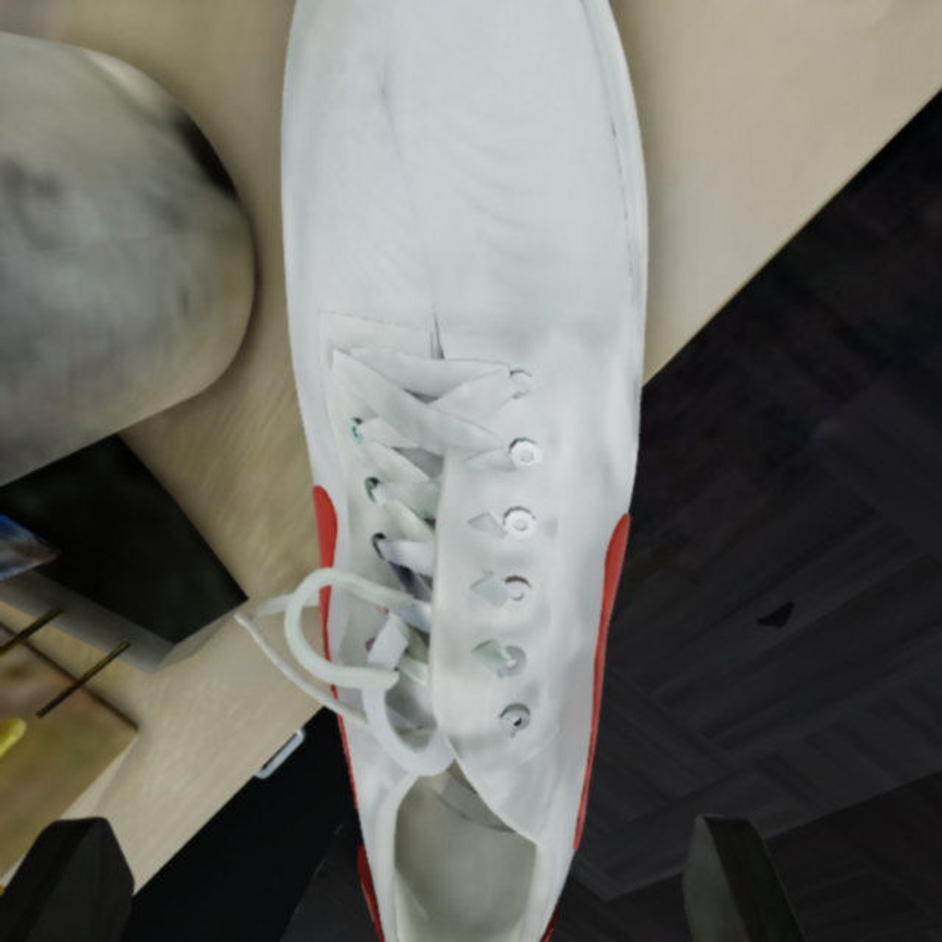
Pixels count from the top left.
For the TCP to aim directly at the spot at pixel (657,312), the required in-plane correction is 5.1 cm to the right and 6.6 cm up.
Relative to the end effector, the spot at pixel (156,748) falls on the left.
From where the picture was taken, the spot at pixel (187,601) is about 20.4 cm away.
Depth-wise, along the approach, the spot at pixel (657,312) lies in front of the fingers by 6.7 cm.
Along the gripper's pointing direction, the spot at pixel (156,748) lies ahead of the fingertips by 13.8 cm.
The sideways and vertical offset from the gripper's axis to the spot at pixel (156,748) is 14.8 cm to the left and 16.2 cm down.
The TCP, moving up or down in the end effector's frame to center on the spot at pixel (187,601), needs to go 3.8 cm down.
